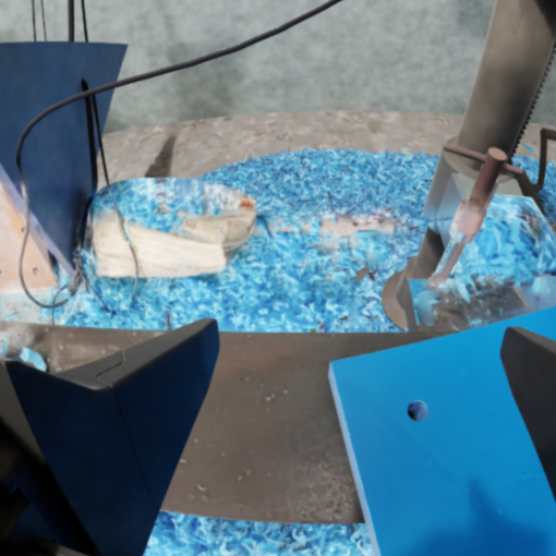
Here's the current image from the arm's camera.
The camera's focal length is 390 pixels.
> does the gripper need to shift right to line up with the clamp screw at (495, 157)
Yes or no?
Yes.
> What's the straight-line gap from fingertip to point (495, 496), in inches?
About 10.3 inches.
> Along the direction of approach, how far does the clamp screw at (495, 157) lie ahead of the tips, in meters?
0.205 meters in the pointing direction.
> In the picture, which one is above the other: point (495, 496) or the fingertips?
The fingertips appear above point (495, 496) in the picture.
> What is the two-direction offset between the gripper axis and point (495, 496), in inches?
You'd move 5.1 inches right and 8.1 inches down.
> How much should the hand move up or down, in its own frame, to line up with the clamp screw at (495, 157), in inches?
It's 2.1 inches up.
